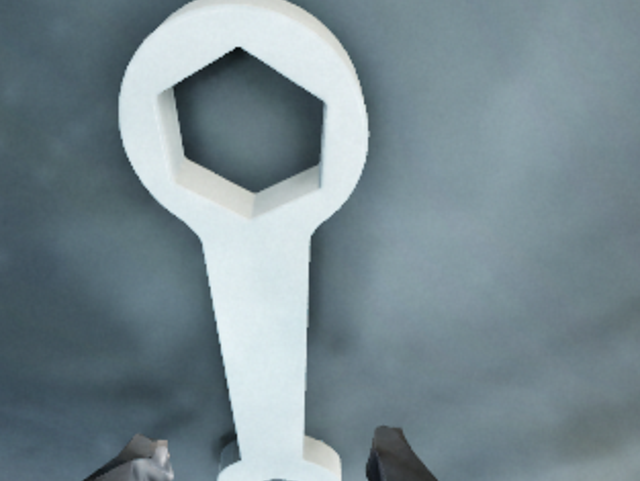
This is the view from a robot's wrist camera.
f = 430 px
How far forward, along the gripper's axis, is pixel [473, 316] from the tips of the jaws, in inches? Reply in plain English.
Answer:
Along the tool axis, pixel [473, 316] sits beyond the tool tip by 0.6 inches.
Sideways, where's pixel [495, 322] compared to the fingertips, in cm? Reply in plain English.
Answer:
The TCP must translate sideways to align with pixel [495, 322], by 5.6 centimeters right.
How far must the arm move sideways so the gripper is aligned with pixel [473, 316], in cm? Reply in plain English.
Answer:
Seen from the wrist camera, pixel [473, 316] is offset from the fingertips by 5.0 centimeters right.
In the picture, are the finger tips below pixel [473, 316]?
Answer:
Yes.
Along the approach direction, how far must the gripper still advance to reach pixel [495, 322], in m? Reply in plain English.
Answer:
The gripper's remaining advance to be level with pixel [495, 322] is 0.017 meters.
